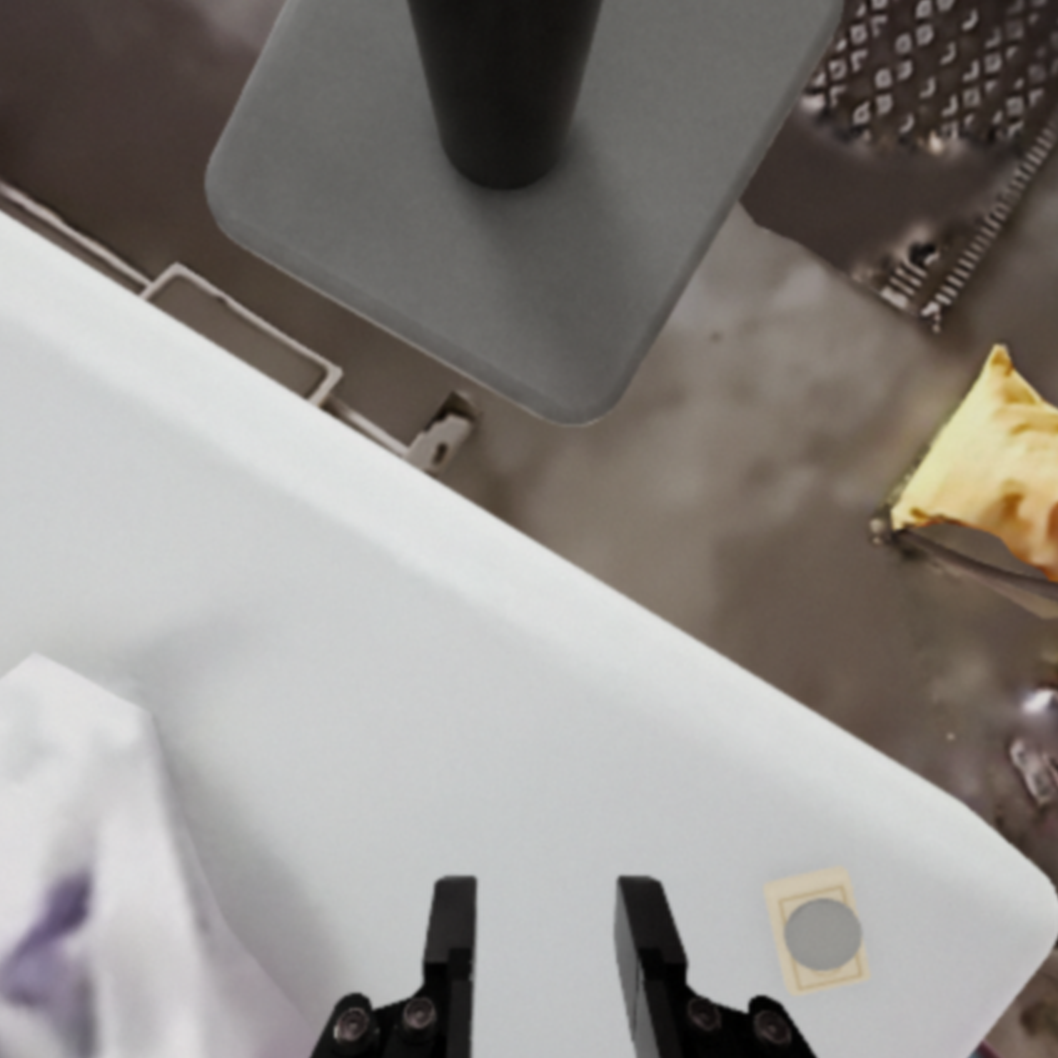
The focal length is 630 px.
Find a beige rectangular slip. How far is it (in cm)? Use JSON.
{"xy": [802, 976], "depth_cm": 19.4}
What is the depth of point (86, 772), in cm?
17.0
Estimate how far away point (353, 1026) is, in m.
0.094
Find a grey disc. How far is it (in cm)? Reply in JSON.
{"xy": [822, 941], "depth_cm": 19.0}
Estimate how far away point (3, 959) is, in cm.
16.7
